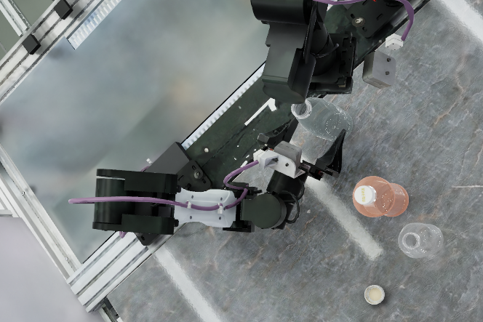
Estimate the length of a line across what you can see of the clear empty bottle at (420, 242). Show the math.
Physical size ≈ 5.6 cm
Edges: (419, 222), (422, 257)
Apparent size = √((422 − 419)² + (257 − 222)²) = 35 px
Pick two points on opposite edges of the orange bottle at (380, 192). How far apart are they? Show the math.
Physical size ≈ 6.3 cm
Edges: (380, 177), (380, 216)
Apparent size = 216 − 177 = 39 px
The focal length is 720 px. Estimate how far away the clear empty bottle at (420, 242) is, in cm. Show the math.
Depth = focal length × physical size ÷ apparent size = 720 × 5.6 ÷ 35 = 115.2 cm
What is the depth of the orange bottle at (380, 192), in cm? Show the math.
Depth = focal length × physical size ÷ apparent size = 720 × 6.3 ÷ 39 = 116.3 cm
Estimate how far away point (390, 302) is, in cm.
130.6
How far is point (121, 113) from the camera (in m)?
1.534
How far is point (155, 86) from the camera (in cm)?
150.7
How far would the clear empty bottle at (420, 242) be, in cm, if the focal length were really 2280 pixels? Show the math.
Depth = focal length × physical size ÷ apparent size = 2280 × 5.6 ÷ 35 = 364.8 cm
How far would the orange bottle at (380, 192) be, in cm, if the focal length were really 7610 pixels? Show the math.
Depth = focal length × physical size ÷ apparent size = 7610 × 6.3 ÷ 39 = 1229.3 cm
